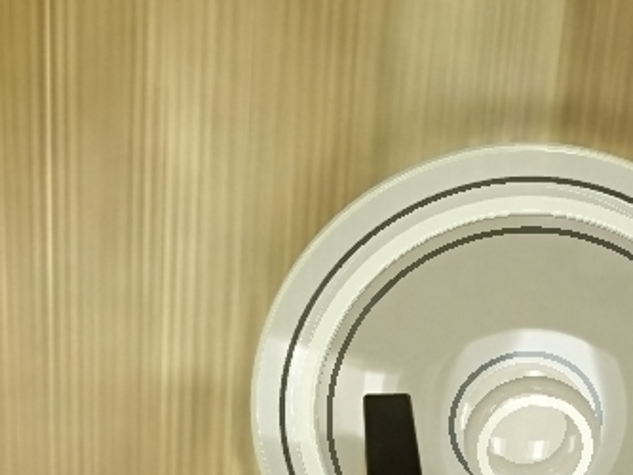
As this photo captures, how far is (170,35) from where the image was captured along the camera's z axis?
0.586ft

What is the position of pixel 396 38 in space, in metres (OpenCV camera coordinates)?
(0.013, -0.032, 0.178)

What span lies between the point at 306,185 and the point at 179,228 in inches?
0.90

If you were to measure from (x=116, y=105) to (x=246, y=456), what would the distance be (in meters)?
0.066

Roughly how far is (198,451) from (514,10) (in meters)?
0.095

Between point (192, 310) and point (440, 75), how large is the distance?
5.9 centimetres

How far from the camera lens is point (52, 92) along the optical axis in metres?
0.182

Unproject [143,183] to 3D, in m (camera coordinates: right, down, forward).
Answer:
(-0.029, -0.009, 0.185)

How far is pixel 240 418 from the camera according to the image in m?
0.196

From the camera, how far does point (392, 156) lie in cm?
18.3

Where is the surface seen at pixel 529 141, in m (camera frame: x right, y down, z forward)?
(0.036, -0.016, 0.181)

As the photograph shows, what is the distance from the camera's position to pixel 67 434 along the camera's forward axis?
0.649ft

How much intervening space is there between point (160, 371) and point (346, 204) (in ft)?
0.146

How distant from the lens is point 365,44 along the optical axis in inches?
7.01

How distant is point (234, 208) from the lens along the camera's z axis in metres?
0.186

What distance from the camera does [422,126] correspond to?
18.1cm

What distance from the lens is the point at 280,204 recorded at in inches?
7.30
